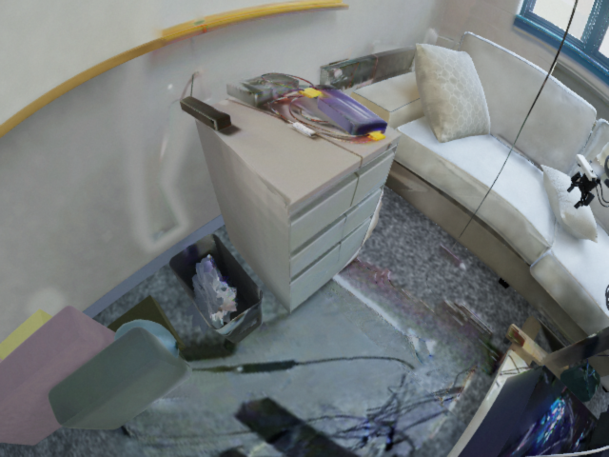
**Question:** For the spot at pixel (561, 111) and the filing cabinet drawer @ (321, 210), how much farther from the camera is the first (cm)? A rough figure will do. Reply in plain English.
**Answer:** The gap is 29 centimetres.

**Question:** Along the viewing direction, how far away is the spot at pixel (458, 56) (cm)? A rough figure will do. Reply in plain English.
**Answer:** It's roughly 105 centimetres from the lens.

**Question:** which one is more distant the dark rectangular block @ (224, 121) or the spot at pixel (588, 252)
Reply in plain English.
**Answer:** The spot at pixel (588, 252) is further away.

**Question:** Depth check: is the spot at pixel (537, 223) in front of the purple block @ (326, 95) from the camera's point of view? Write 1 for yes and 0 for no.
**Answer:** 0

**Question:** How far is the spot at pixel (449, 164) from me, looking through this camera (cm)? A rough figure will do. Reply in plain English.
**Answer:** 106 centimetres or so.

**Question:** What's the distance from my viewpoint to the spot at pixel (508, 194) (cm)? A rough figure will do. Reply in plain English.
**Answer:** Roughly 95 centimetres from the viewpoint.

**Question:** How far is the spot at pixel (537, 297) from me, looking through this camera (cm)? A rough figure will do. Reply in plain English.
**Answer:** About 100 centimetres.

